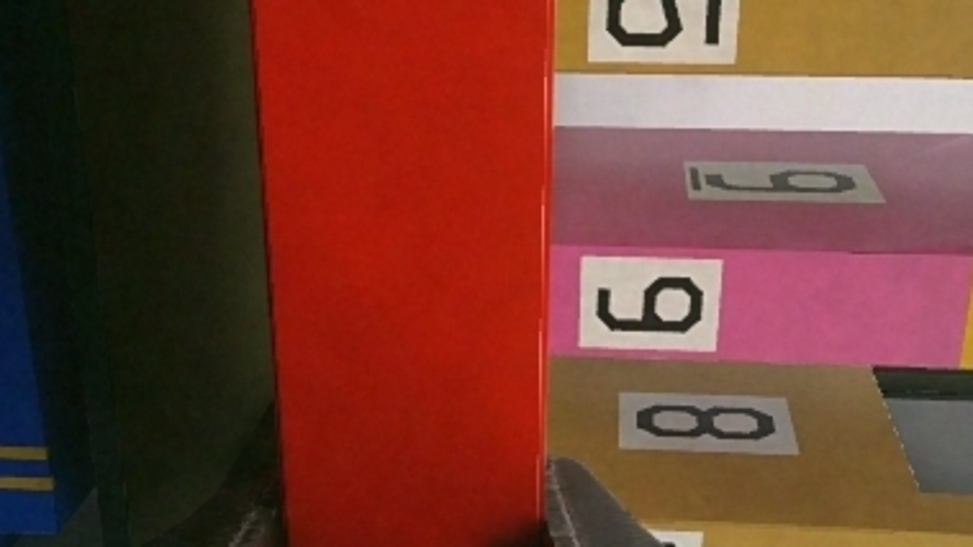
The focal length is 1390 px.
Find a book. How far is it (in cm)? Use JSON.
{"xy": [843, 219], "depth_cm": 31.3}
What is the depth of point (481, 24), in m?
0.117
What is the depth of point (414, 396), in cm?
13.1
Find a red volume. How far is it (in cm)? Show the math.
Location: (373, 427)
Endpoints: (266, 312), (548, 312)
Apparent span = 548 - 266 = 282 px
Actual span ~ 2.6 cm
Distance = focal length * actual span / apparent span = 1390 * 2.6 / 282 = 12.8 cm
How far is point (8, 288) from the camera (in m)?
0.309
